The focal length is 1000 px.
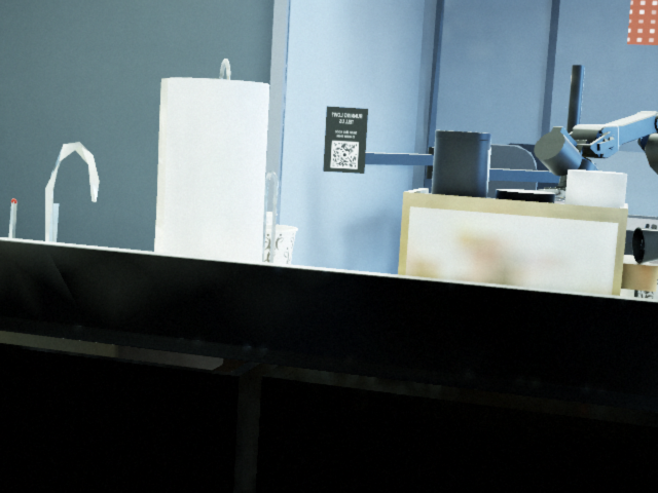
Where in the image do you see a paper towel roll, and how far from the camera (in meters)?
(195, 200), 1.284 meters

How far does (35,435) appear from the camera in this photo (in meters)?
1.332

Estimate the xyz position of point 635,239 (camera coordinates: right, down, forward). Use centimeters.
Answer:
(35.4, -0.8, 115.0)

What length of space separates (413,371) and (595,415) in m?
0.234

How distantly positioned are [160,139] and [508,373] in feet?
1.836

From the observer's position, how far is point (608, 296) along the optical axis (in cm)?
111.3

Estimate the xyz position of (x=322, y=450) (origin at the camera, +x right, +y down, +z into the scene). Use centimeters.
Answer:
(-0.9, 26.4, 129.0)

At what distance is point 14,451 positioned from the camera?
1.343 m

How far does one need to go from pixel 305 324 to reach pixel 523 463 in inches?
12.53

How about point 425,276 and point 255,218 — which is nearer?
point 425,276

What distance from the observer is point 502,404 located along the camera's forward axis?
123.5 cm

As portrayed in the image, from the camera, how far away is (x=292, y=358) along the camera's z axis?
121.4 cm

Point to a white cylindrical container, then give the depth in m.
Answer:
(593, 184), 1.128 m

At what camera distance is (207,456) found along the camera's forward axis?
1.265m

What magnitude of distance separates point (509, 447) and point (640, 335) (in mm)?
229

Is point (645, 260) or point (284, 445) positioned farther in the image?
point (284, 445)

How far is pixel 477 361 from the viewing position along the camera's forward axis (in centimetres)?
115.2

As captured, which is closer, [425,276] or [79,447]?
[425,276]

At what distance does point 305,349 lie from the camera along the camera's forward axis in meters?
1.209
